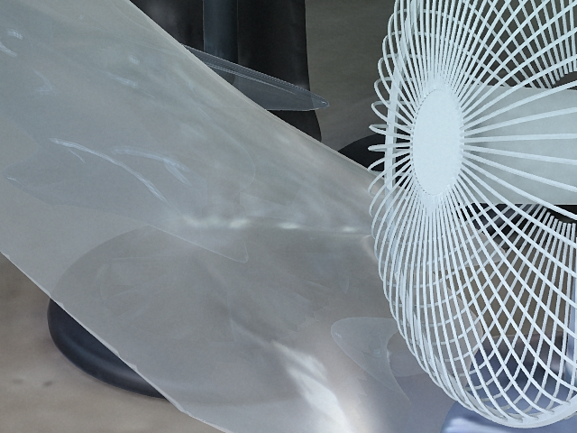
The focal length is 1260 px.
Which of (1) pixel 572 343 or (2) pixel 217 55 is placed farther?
(2) pixel 217 55

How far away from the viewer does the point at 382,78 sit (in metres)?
1.066

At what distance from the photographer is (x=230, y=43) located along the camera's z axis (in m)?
1.296

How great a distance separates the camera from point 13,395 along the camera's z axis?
127.2cm

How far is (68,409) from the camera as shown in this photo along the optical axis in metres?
1.248

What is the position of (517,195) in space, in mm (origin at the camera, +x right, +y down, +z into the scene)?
(172, -16, 943)

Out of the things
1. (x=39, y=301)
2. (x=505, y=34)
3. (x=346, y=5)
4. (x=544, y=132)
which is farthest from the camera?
(x=346, y=5)

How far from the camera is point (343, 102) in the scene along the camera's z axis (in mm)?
2065

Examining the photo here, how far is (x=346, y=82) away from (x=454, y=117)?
125.2cm

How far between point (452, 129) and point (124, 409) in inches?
19.83

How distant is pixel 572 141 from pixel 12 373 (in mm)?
662

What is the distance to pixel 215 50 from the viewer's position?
51.04 inches

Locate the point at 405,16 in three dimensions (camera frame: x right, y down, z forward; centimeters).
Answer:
(23.4, -40.0, 252.5)

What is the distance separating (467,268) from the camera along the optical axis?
5.001 ft

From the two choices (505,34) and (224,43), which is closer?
(224,43)

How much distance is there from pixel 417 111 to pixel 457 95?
65mm

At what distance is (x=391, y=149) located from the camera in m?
1.156
